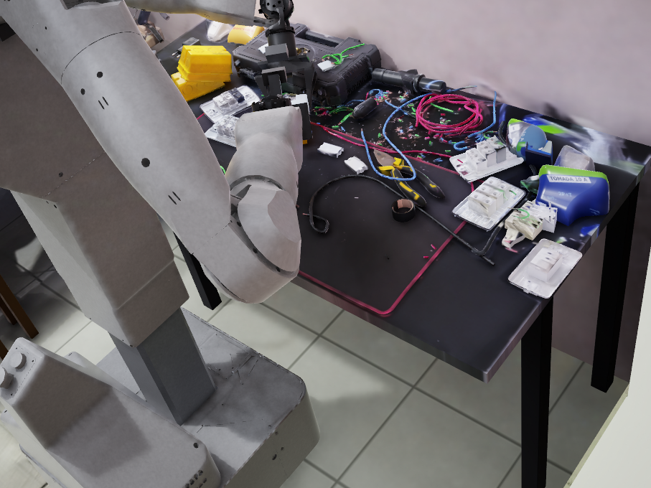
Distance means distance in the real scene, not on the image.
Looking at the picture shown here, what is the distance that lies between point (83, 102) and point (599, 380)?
4.786 feet

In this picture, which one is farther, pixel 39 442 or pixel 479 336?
pixel 39 442

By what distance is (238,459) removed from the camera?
1706 millimetres

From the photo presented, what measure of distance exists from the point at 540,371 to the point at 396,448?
1.938 feet

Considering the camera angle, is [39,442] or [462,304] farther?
[39,442]

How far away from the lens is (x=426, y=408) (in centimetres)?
200.5

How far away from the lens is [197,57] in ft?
5.85

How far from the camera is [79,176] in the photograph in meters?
1.29

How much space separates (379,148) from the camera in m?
1.59

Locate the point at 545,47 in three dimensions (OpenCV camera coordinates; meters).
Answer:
(0.405, -0.364, 1.481)

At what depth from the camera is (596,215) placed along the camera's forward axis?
136.5 centimetres

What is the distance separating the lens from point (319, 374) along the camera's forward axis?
2135mm

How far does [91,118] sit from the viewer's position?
92.9 cm

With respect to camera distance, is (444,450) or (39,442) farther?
(444,450)

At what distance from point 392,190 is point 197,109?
1.820 ft

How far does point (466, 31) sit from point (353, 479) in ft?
3.44

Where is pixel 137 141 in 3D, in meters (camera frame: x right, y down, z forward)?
(-0.212, -0.115, 0.904)
